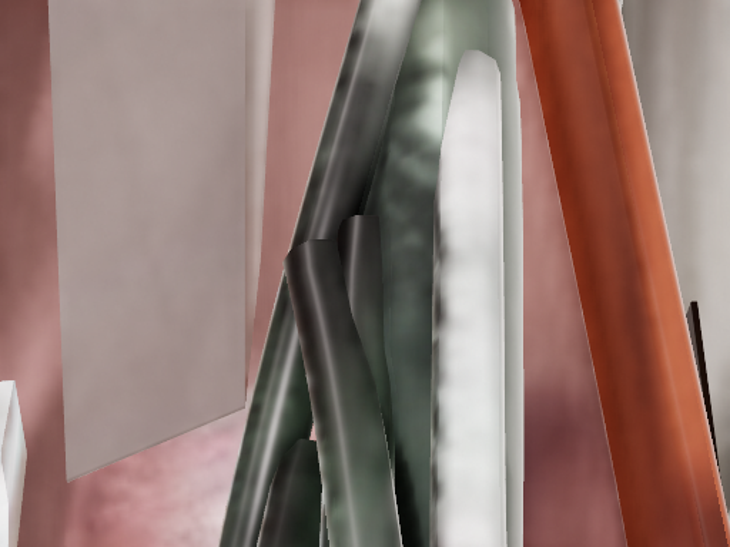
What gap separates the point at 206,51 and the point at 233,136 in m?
0.022

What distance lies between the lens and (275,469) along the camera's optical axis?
1.622ft

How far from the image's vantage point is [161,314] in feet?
1.814

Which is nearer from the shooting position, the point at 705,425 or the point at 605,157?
the point at 705,425

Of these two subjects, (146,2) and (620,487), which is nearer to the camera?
(146,2)

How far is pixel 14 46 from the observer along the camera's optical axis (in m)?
0.667

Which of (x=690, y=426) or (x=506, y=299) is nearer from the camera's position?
(x=506, y=299)

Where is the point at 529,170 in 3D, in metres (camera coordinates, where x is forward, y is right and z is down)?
(0.655, 0.043, -0.027)

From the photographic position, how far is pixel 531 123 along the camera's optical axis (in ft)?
2.174

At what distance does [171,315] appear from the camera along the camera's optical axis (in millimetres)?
555

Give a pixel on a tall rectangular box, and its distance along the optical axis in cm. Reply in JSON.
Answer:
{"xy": [160, 69], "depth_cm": 52.6}

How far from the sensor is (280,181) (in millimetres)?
646

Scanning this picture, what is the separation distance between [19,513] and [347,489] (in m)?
0.147

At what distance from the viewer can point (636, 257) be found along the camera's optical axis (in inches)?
24.22

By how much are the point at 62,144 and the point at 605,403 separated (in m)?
0.184

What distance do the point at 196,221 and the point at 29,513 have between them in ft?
0.331

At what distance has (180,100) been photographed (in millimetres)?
532

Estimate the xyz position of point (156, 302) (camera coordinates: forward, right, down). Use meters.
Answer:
(0.551, -0.046, 0.006)
